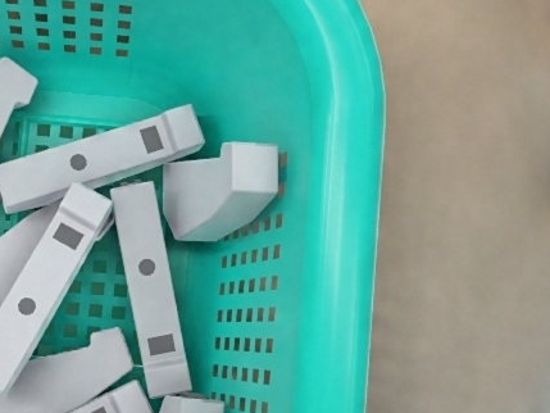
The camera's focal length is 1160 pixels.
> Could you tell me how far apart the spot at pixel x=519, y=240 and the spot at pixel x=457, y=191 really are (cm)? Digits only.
1.6
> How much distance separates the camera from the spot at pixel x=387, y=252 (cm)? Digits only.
24.4
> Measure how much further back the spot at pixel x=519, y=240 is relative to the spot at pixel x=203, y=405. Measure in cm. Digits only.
3.6
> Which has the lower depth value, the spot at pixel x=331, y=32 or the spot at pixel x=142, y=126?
spot at pixel x=331, y=32
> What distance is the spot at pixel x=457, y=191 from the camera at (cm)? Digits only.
24.7
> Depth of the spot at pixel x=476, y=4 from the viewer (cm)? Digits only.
25.1
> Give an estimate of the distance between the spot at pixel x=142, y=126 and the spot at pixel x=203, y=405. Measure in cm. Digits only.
5.6
